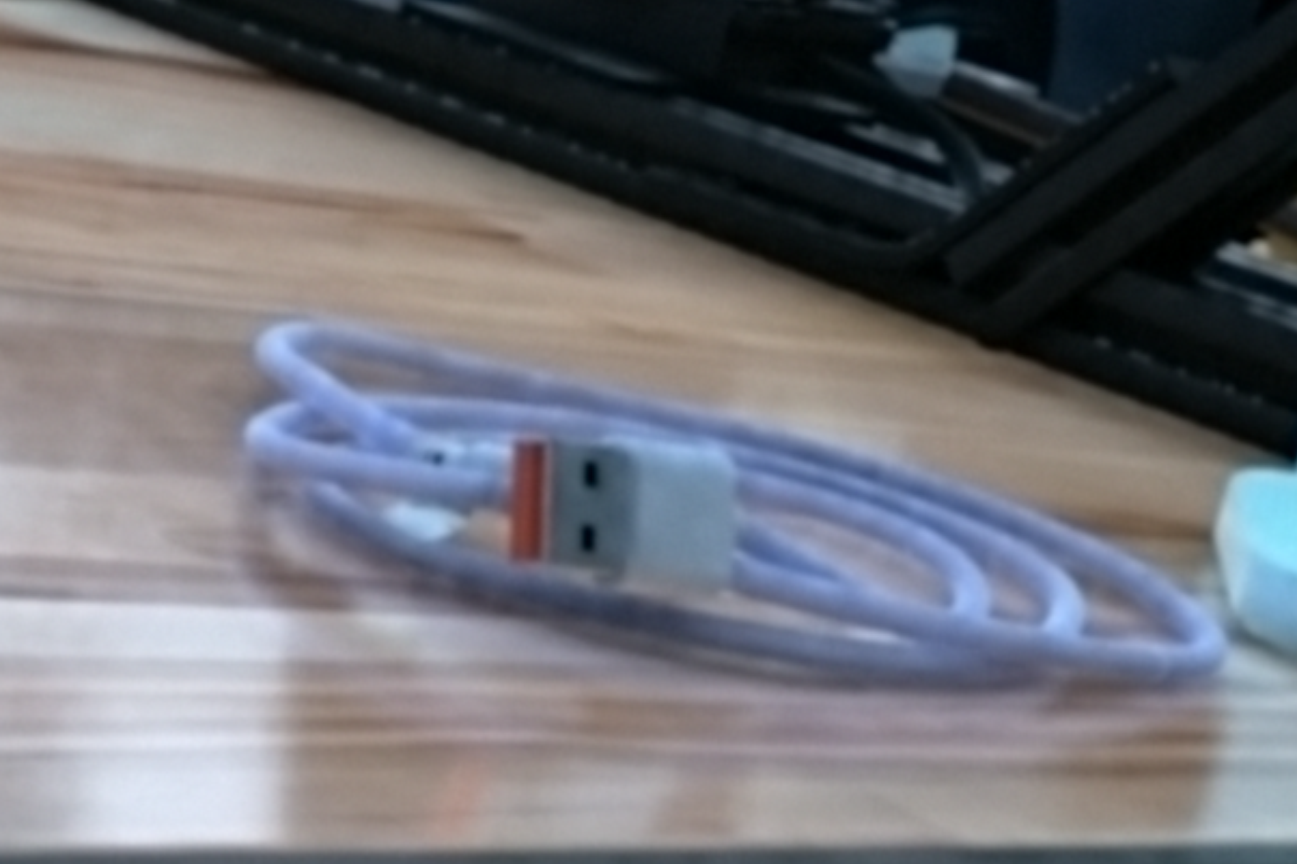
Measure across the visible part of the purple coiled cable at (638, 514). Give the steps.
Physical size ≈ 11.1 cm
Edges: (249, 424), (1227, 652)
Size in pixels = sqrt((1227 - 249)^2 + (652 - 424)^2) = 1004 px
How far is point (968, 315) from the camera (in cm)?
68.7
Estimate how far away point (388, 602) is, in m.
0.40
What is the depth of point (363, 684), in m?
0.37
